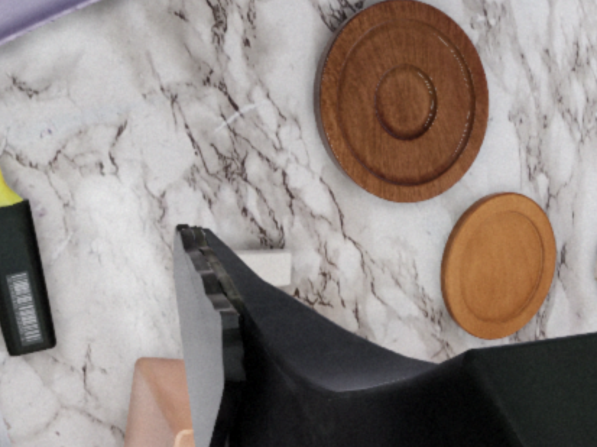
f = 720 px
1. The surface at (x=221, y=441) closer than the surface at (x=391, y=123)?
yes
2. Depth comparison between the surface at (x=45, y=291) and the dark brown coaster at (x=399, y=67): which is farther?
the dark brown coaster at (x=399, y=67)
3. Looking at this photo, what's the depth of the light brown coaster at (x=495, y=250)?
43.6 centimeters
